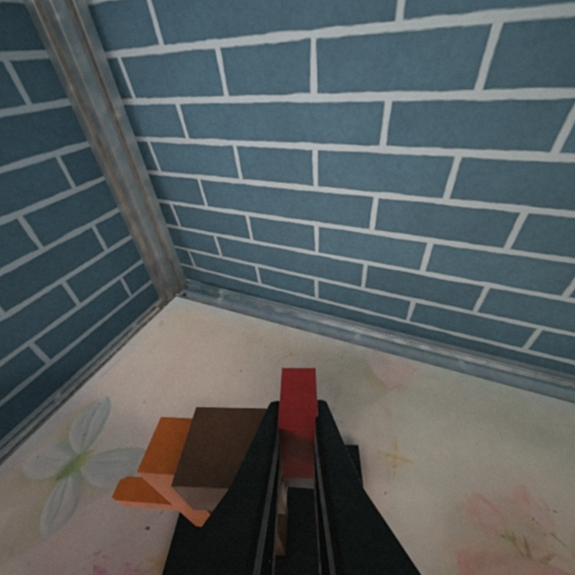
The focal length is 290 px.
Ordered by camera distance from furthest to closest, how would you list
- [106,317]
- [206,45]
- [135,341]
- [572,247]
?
1. [106,317]
2. [135,341]
3. [206,45]
4. [572,247]

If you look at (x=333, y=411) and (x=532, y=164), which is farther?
(x=333, y=411)

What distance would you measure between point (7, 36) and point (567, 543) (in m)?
0.61

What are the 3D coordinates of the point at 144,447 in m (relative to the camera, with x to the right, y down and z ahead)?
(-0.132, 0.148, 0.277)

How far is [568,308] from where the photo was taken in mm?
274

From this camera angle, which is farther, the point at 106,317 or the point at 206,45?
the point at 106,317

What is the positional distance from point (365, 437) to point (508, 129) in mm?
279

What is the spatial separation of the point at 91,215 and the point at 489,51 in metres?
0.42

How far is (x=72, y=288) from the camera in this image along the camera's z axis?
0.36m

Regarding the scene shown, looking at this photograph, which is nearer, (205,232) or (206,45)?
(206,45)

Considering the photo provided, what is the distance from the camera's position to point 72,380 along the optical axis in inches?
14.94

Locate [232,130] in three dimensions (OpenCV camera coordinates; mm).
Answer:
(-58, -166, 304)

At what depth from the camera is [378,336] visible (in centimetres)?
38.2

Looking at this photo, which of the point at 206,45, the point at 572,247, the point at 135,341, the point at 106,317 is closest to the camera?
the point at 572,247

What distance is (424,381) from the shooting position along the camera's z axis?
307 millimetres

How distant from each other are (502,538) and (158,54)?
1.658 ft

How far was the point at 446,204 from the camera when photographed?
0.26m

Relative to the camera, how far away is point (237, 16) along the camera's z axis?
23.5 cm

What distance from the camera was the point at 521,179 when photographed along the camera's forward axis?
0.22m

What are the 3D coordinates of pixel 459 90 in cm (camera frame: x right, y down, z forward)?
(12.6, -14.5, 20.6)

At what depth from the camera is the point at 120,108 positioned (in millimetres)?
321

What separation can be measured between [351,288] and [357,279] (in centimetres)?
1.9

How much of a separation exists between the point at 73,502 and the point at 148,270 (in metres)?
0.29
